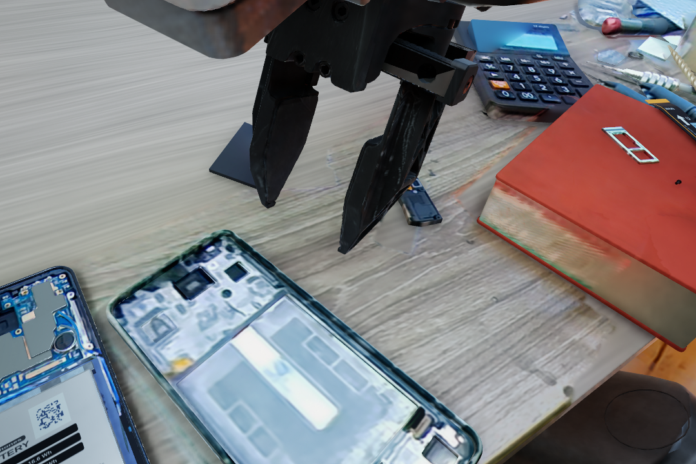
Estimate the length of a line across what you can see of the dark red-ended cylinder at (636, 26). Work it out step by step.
Actual size ≈ 7.5 cm
Opposite edges: (601, 26), (667, 26)
Size in pixels = 667 - 601 = 66 px
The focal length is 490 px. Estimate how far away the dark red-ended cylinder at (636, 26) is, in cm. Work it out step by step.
Depth = focal length × actual size / size in pixels = 490 × 7.5 / 66 = 55.7 cm
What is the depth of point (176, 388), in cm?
19.7
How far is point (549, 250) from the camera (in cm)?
26.7
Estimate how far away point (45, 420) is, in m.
0.180
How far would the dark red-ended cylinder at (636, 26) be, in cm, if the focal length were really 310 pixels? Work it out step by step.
Depth = focal length × actual size / size in pixels = 310 × 7.5 / 66 = 35.2 cm
